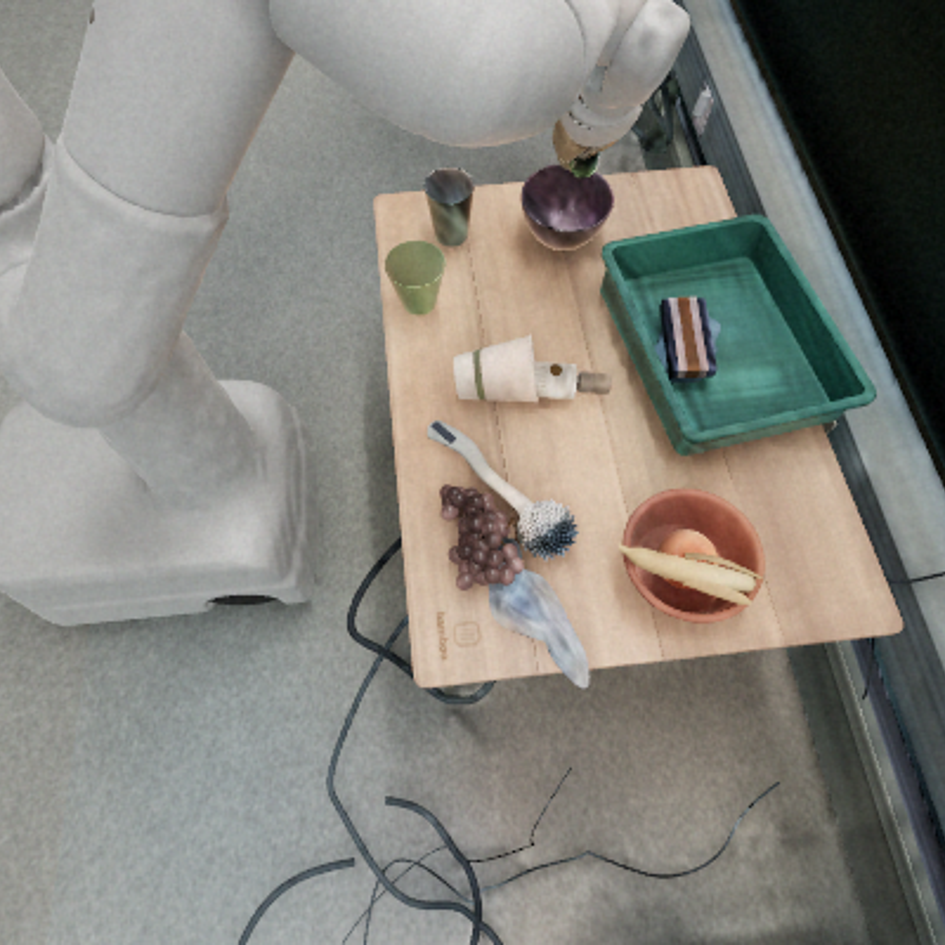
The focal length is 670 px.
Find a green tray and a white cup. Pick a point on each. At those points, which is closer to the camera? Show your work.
Green tray: pixel (766, 331), depth ≈ 99.5 cm
White cup: pixel (480, 374), depth ≈ 89.6 cm
Depths: 89.6 < 99.5
Closer: white cup
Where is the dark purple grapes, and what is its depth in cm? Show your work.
Position in the image: (480, 539)
Opposite edges: (471, 486), (491, 583)
Span in pixels = √((491 - 471)² + (583 - 486)²) = 99 px
Actual span ≈ 13.1 cm
Distance = focal length × actual span / span in pixels = 670 × 13.1 / 99 = 88.7 cm
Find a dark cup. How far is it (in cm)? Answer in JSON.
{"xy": [445, 218], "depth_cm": 101.0}
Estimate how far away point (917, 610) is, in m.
0.852
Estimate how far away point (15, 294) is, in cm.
55.5
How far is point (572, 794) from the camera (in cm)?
114.7
